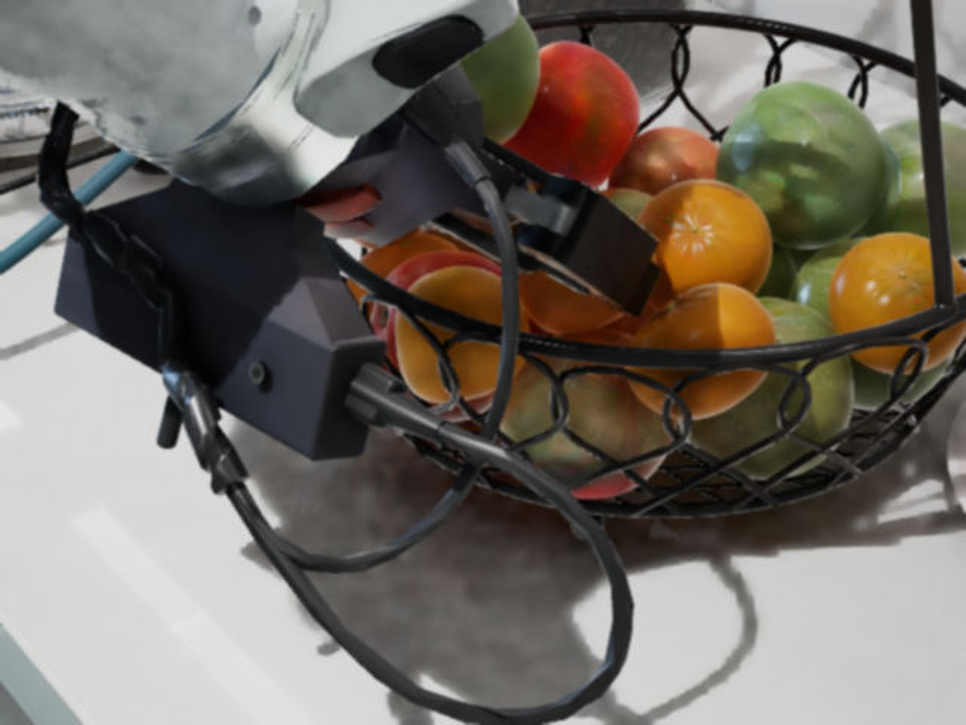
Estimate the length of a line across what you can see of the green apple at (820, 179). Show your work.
Real span ≈ 6.9 cm
Opposite edges: (748, 101), (863, 225)
Span in pixels = √((863 - 748)² + (225 - 101)²) = 169 px
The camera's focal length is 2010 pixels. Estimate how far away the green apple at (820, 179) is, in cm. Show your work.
Depth = focal length · real span / span in pixels = 2010 · 6.9 / 169 = 82.1 cm
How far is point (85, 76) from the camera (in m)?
0.538
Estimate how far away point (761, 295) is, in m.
0.812
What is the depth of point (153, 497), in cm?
80.7
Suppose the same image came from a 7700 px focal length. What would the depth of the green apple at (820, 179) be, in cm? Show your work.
Depth = focal length · real span / span in pixels = 7700 · 6.9 / 169 = 314.4 cm
